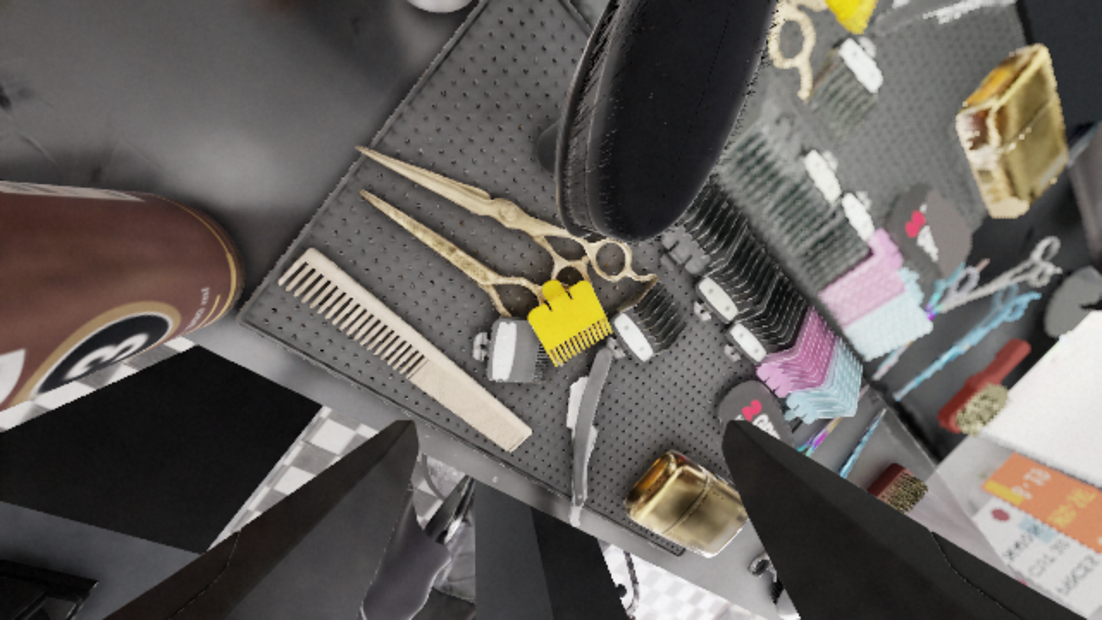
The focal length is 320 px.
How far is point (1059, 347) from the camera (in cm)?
15.3
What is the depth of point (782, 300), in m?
0.249
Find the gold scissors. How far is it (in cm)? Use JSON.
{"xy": [412, 226], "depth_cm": 18.3}
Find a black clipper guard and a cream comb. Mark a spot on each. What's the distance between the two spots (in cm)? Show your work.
Black clipper guard: pixel (751, 341), depth ≈ 25.9 cm
Cream comb: pixel (496, 424), depth ≈ 22.9 cm
Offset across the image ≈ 20.7 cm
Depth offset = 25.9 - 22.9 = 3.0 cm
Total distance = √(offset across the image² + depth offset²) = √(20.7² + 3.0²) = 20.9 cm
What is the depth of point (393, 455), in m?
0.071
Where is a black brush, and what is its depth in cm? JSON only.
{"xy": [624, 126], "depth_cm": 7.8}
